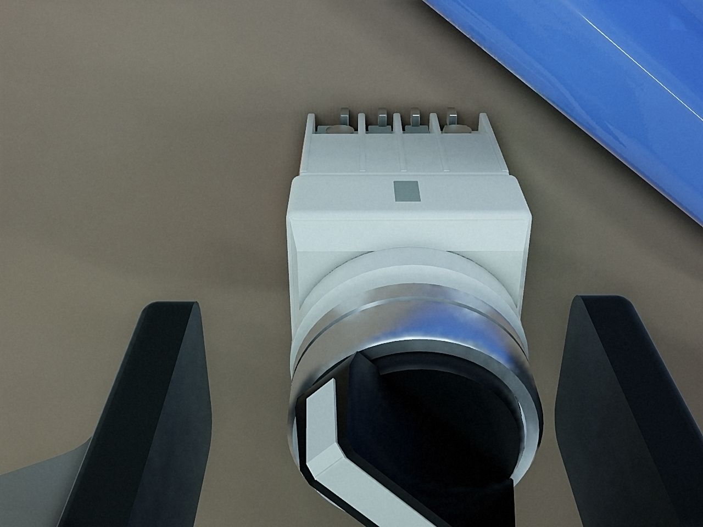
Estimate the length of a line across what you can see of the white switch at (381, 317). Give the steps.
Physical size ~ 2.8 cm
Edges: (291, 318), (520, 316)
Apparent size = sqrt((520 - 291)**2 + (318 - 316)**2) = 229 px
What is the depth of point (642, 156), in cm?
10.6
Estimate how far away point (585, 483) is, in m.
0.09
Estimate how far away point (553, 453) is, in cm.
17.0
